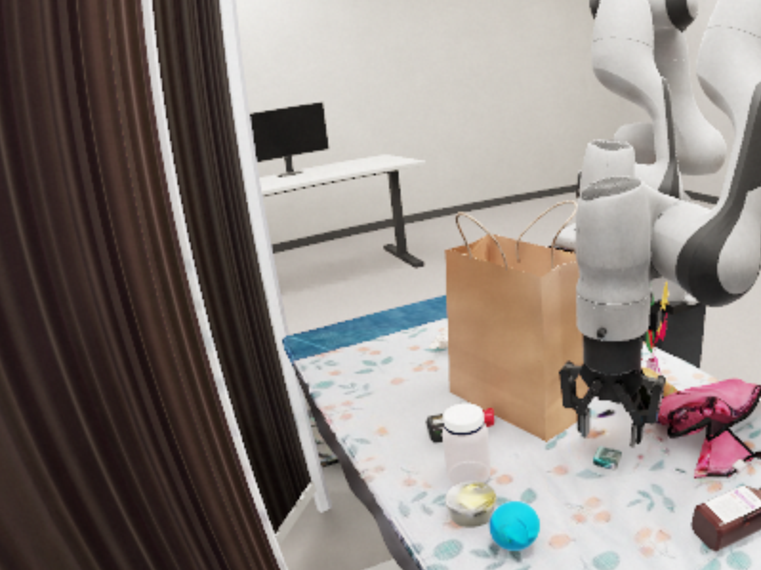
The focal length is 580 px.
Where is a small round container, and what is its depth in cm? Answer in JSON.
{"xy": [473, 509], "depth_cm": 67.0}
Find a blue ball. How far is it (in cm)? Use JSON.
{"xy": [506, 521], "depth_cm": 61.1}
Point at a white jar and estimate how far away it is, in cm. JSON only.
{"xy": [475, 462], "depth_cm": 73.4}
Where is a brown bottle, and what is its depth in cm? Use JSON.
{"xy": [725, 517], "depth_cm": 57.7}
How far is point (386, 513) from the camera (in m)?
0.714
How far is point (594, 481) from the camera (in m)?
0.733
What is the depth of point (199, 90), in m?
1.191
